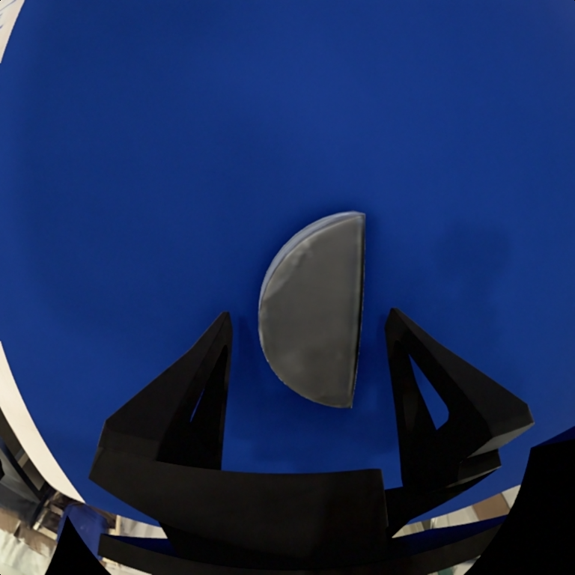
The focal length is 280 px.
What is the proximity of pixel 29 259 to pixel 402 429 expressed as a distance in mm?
237

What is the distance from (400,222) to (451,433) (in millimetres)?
105

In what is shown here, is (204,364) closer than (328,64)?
Yes

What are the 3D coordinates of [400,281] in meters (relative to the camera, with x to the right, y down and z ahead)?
(0.063, -0.004, 0.146)

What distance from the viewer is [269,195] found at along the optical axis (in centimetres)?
13.0

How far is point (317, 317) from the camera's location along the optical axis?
12.7cm

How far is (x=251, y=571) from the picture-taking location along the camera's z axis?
0.033m

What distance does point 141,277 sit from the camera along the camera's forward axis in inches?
5.46

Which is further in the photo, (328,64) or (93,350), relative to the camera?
(93,350)

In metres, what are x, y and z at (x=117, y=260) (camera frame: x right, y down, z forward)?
(-0.094, -0.015, 0.135)

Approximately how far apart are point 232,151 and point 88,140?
0.284 ft

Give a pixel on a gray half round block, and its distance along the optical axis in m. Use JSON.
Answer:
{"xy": [293, 311], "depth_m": 0.126}

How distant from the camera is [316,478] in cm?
4.9

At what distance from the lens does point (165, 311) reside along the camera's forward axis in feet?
0.476

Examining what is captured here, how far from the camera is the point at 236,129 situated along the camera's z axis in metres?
0.119

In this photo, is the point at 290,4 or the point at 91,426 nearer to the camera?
the point at 290,4

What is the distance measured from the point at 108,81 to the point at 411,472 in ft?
0.795

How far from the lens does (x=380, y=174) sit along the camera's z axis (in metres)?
0.129
